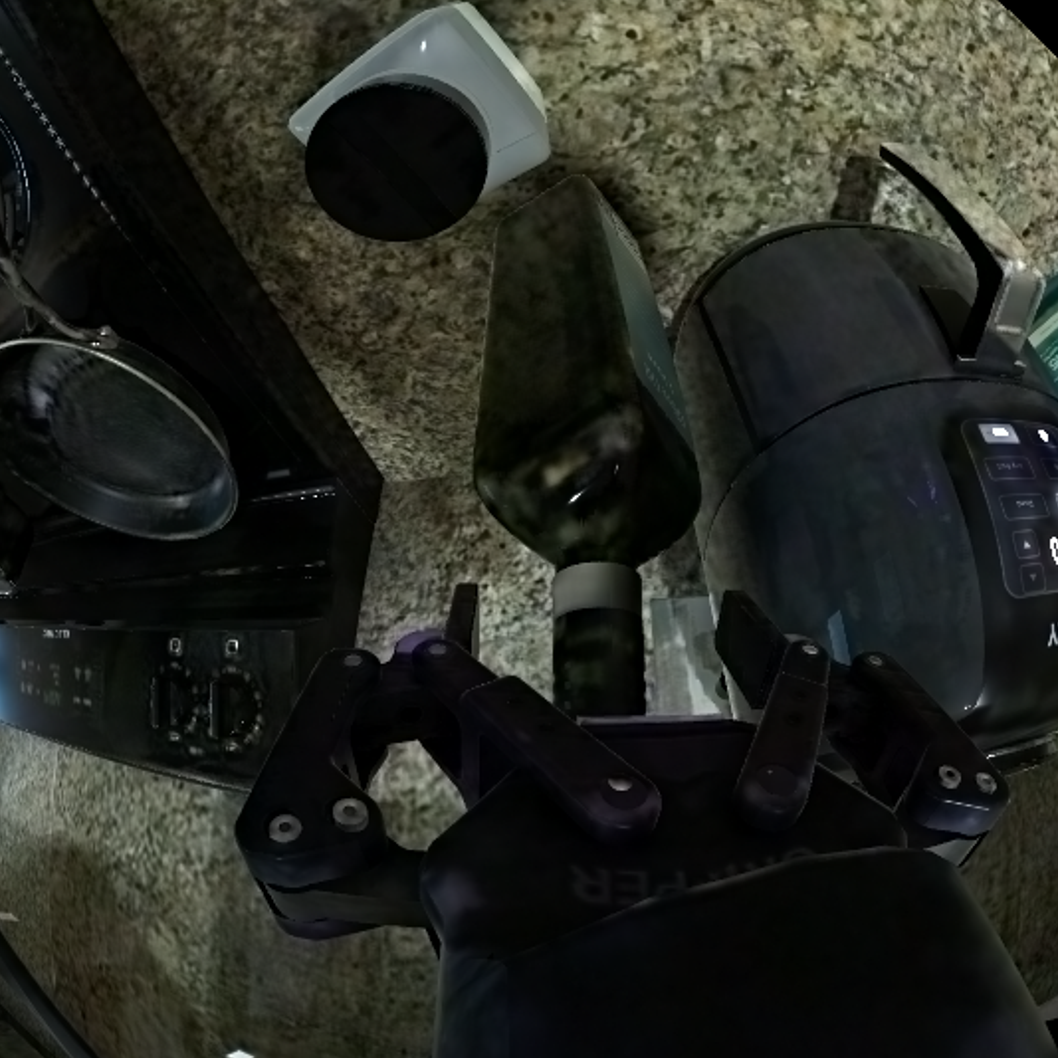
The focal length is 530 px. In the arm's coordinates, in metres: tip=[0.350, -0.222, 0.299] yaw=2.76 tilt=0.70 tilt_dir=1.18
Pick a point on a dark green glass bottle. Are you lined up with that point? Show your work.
Dark green glass bottle: pixel (601, 361)
Going straight down, the gripper lands at: (568, 220)
Gap right in the image ~ -0.002 m
Gap up in the image ~ 0.036 m, after correcting for the viewing angle (in raw pixels, the point is below the landing spot)
Image right, in the arm's axes = (cos(yaw), sin(yaw)) = (cos(2.76), sin(2.76)) = (-0.928, 0.372)
Image up, in the arm's axes = (-sin(yaw), cos(yaw)) = (-0.372, -0.928)
Move = gap right * image right + gap up * image up = -0.002 * (-0.928, 0.372) + 0.036 * (-0.372, -0.928) = (-0.012, -0.034) m
New position = tip + move = (0.350, -0.222) + (-0.012, -0.034) = (0.338, -0.256) m
Length of the move = sqrt((-0.012)**2 + (-0.034)**2) = 0.036 m
Lined up (within 0.02 m)? 0.036 >= 0.02, so no
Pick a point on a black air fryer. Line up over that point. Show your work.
Black air fryer: pixel (858, 329)
Going straight down, the gripper lands at: (568, 220)
Gap right in the image ~ 0.138 m
Gap up in the image ~ 0.032 m, after correcting for the viewing angle (in raw pixels, the point is below the landing spot)
Image right, in the arm's axes = (cos(yaw), sin(yaw)) = (cos(2.76), sin(2.76)) = (-0.928, 0.372)
Image up, in the arm's axes = (-sin(yaw), cos(yaw)) = (-0.372, -0.928)
Move = gap right * image right + gap up * image up = 0.138 * (-0.928, 0.372) + 0.032 * (-0.372, -0.928) = (-0.140, 0.022) m
New position = tip + move = (0.350, -0.222) + (-0.140, 0.022) = (0.210, -0.200) m
Length of the move = sqrt((-0.140)**2 + 0.022**2) = 0.142 m
Lined up before moving (within 0.02 m)? 0.142 >= 0.02, so no
